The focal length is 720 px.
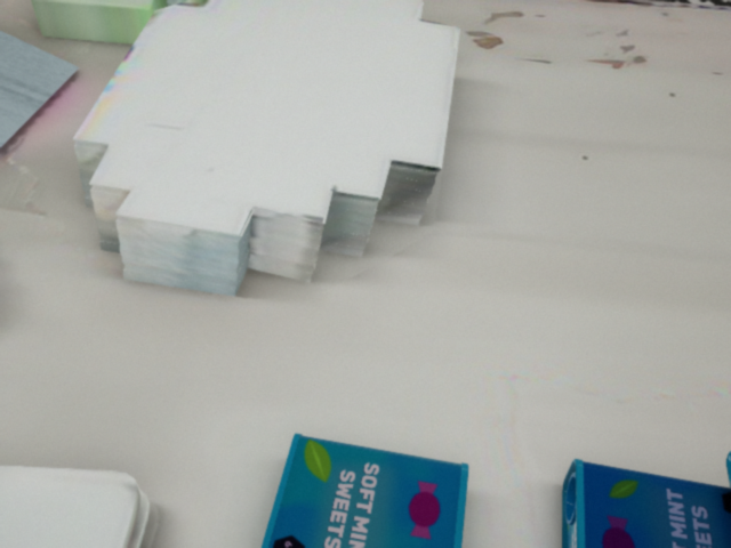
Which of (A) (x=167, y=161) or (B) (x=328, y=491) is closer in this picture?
(B) (x=328, y=491)

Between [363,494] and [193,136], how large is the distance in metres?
0.300

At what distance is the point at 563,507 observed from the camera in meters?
0.417

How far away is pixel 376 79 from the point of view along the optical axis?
608mm

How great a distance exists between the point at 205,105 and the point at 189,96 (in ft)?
0.061

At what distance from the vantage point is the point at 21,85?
690mm

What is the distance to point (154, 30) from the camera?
0.641 m

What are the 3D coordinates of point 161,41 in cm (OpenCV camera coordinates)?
(-17.8, -20.3, 62.9)

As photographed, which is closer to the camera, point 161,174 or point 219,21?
point 161,174

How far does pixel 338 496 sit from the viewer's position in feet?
1.258

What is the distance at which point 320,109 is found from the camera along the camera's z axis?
574 millimetres

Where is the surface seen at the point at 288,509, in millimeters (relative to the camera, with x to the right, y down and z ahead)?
(-40, 124, 377)

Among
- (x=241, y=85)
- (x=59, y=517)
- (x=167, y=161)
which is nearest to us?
(x=59, y=517)

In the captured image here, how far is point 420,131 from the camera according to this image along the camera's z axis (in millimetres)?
561

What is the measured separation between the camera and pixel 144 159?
0.520 metres

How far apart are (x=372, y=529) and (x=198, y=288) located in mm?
234

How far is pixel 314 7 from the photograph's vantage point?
0.686m

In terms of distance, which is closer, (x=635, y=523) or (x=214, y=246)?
(x=635, y=523)

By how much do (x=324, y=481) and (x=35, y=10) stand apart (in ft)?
2.036

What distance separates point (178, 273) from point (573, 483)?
0.987ft

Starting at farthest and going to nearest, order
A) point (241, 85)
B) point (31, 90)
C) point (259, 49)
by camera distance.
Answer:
point (31, 90) > point (259, 49) > point (241, 85)

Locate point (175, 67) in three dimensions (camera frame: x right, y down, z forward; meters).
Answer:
(-0.159, -0.173, 0.602)

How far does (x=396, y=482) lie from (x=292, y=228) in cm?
19.3
